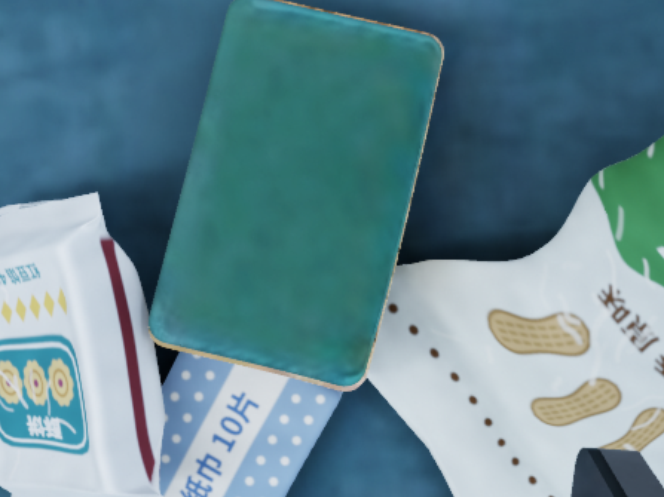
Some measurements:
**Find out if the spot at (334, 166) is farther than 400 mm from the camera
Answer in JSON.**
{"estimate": false}

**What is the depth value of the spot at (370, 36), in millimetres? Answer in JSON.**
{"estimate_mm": 332}

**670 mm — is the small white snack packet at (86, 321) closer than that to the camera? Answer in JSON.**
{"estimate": true}

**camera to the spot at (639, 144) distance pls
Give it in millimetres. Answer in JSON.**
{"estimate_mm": 360}

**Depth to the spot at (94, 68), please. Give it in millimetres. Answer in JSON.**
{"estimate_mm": 376}

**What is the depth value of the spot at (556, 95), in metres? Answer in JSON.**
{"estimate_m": 0.361}

